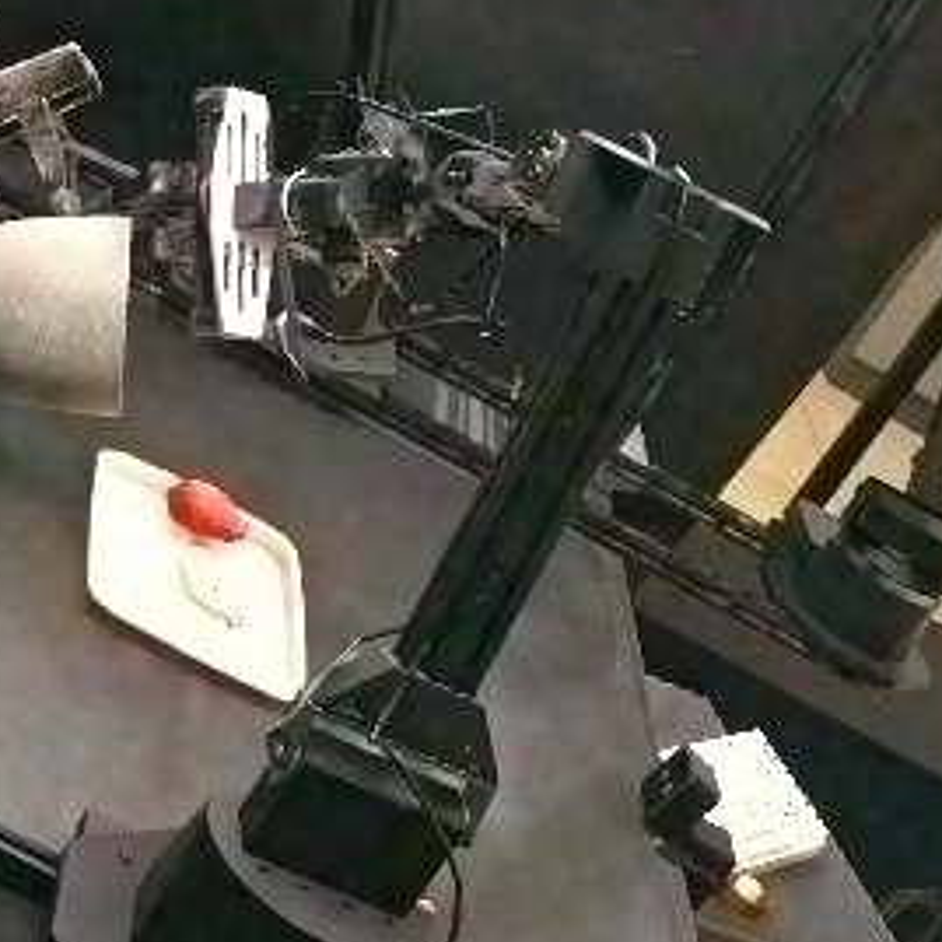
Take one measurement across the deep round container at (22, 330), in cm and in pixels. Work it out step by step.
True size ~ 11.4 cm
Edges: (29, 405), (39, 217)
Size in the image = sqrt((39 - 29)**2 + (405 - 217)**2) = 188 px
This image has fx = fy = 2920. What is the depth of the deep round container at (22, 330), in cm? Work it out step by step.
Depth = focal length * true size / size in the image = 2920 * 11.4 / 188 = 177.1 cm
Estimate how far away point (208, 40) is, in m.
2.381
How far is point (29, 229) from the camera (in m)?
1.771
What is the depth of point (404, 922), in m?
1.385
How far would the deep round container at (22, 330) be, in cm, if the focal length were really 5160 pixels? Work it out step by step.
Depth = focal length * true size / size in the image = 5160 * 11.4 / 188 = 312.9 cm
